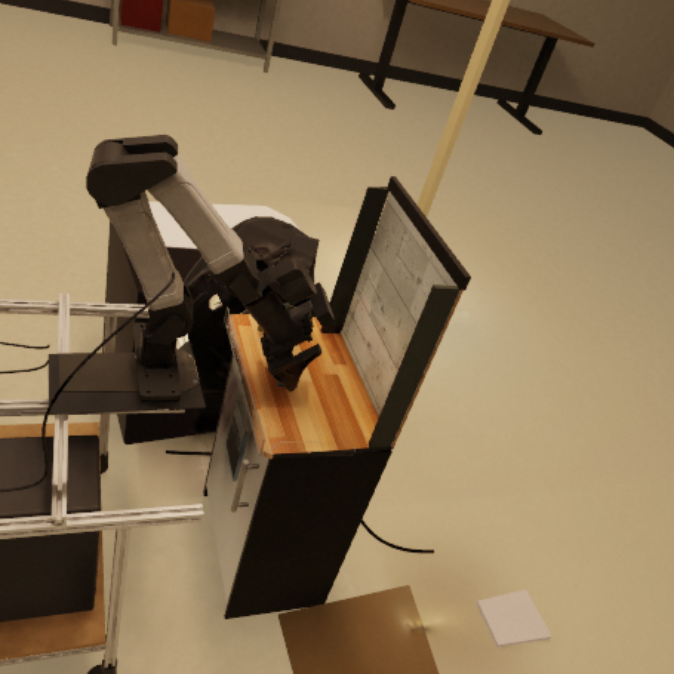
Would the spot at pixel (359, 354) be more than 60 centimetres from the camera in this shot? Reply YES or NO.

YES

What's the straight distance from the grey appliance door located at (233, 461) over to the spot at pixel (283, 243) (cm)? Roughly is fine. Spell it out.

Sixty-two centimetres

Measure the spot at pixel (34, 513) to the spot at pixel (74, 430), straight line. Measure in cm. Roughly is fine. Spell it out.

Fifty-five centimetres

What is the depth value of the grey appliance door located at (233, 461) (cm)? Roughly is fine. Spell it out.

One hundred thirty-four centimetres

